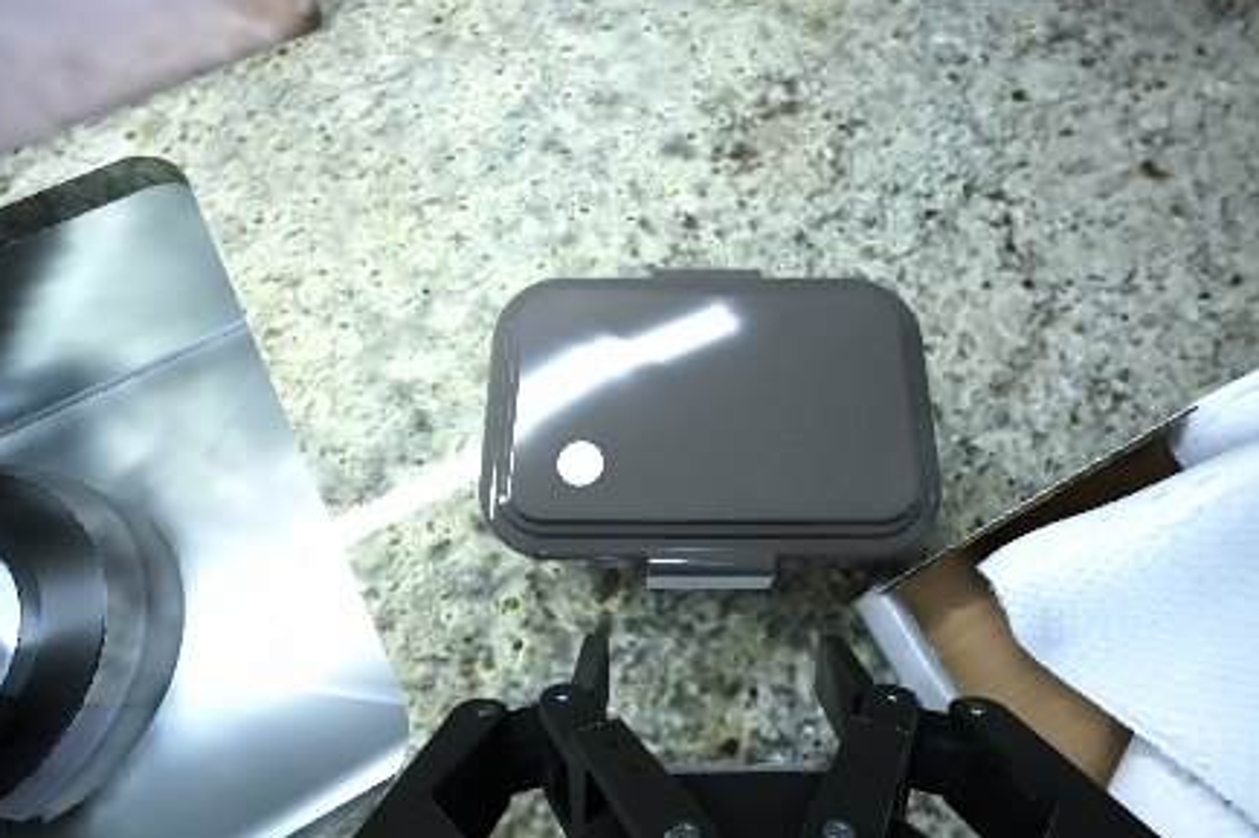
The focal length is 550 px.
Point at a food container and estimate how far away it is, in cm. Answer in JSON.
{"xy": [590, 453], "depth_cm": 21.0}
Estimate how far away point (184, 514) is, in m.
0.43
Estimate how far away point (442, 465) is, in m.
0.29
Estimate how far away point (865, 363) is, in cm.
22.1
